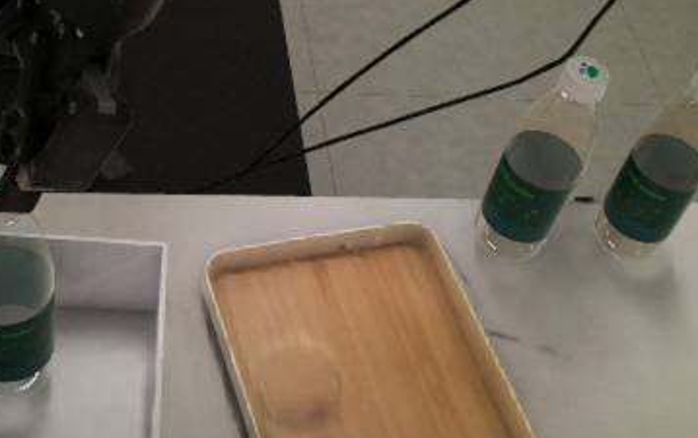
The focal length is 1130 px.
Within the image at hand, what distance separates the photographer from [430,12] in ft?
6.421

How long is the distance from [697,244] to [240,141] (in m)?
0.683

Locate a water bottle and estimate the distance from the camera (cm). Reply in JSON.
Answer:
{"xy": [558, 158], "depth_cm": 81.5}

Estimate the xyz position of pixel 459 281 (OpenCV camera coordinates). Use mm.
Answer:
(87, 49, 891)

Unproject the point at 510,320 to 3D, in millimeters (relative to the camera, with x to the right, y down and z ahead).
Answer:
(125, 78, 876)

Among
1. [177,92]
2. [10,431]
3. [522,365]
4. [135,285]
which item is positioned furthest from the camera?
[177,92]

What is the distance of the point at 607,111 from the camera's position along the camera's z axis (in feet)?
6.160

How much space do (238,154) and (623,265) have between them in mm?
653

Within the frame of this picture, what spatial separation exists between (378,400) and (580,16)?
1383mm

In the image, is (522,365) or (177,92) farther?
(177,92)

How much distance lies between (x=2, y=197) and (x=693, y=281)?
1.936ft

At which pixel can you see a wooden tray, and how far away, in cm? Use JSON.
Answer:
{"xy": [370, 427], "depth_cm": 78.4}

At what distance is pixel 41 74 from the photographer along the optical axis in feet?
1.779

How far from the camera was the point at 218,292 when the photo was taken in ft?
2.733

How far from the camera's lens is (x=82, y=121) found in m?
0.512

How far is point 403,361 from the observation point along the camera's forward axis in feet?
2.708

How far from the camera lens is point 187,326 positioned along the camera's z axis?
81.7 cm

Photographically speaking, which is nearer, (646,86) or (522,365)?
(522,365)

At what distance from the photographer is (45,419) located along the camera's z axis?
0.745 m
